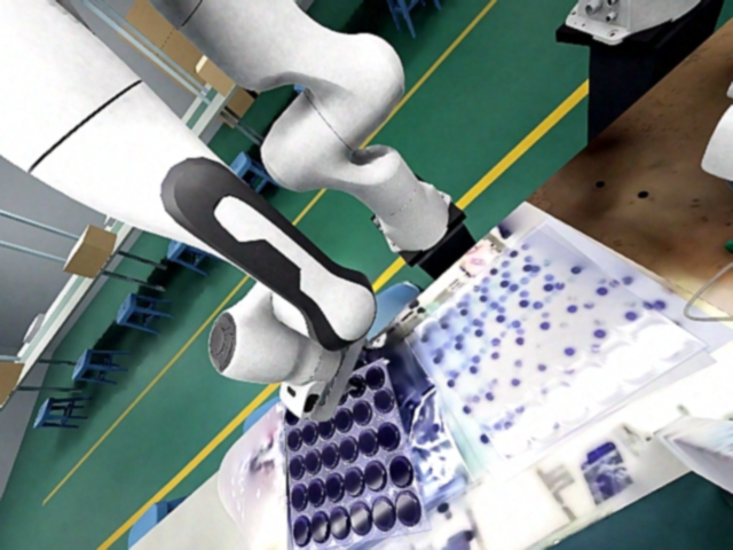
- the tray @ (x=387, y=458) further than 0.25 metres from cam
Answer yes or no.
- yes
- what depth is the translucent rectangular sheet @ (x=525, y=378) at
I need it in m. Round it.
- 0.46 metres
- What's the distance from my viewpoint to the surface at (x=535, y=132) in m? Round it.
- 1.46 metres
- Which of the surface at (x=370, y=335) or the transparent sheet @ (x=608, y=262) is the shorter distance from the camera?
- the transparent sheet @ (x=608, y=262)
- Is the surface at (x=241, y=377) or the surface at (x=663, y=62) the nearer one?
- the surface at (x=241, y=377)
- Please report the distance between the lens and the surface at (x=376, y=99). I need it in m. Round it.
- 0.38 metres
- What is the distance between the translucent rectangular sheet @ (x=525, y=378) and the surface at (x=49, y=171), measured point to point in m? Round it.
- 0.60 metres
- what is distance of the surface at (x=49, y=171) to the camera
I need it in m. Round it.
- 0.19 metres
